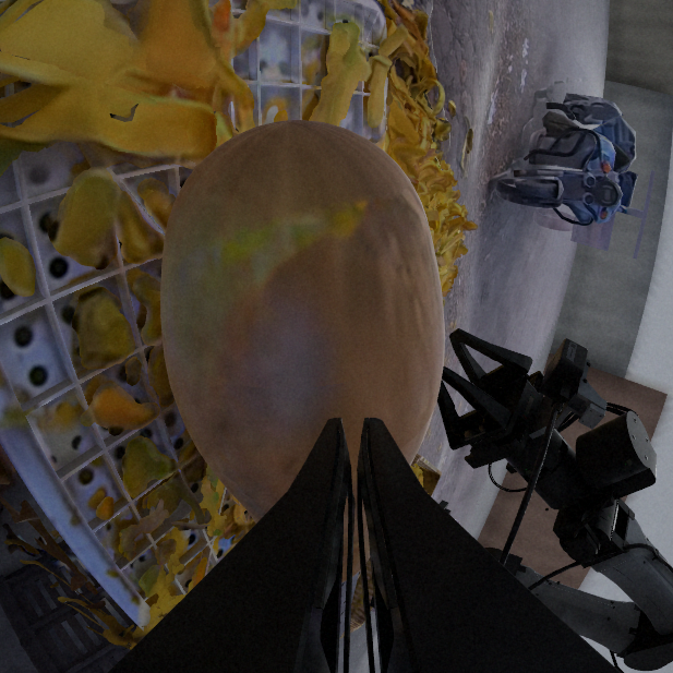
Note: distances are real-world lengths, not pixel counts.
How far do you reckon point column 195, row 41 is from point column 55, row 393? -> 17.5cm
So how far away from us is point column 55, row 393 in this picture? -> 16.3cm
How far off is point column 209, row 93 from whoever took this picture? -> 18.6cm
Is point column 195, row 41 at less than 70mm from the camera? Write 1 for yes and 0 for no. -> 0
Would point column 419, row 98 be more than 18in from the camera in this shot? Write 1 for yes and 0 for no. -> 1
